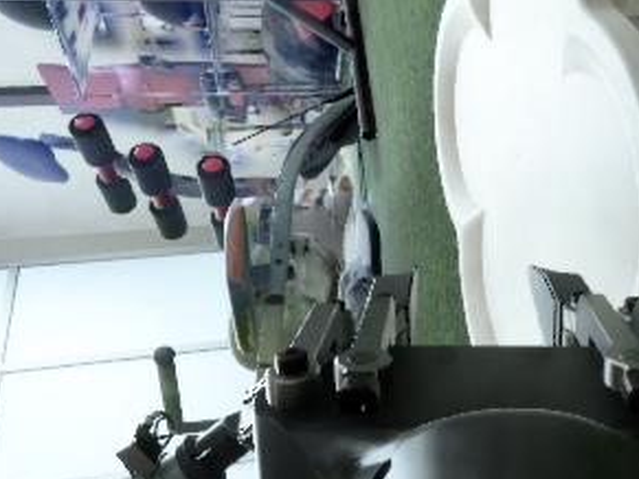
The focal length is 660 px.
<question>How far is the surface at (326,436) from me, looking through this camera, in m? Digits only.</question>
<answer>0.114</answer>
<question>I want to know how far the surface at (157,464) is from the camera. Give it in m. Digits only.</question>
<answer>0.783</answer>
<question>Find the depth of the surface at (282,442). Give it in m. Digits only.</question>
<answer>0.118</answer>
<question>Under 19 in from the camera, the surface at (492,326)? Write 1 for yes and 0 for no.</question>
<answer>0</answer>
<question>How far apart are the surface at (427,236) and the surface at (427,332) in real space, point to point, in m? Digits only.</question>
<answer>0.197</answer>
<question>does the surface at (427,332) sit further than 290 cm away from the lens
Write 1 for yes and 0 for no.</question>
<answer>0</answer>
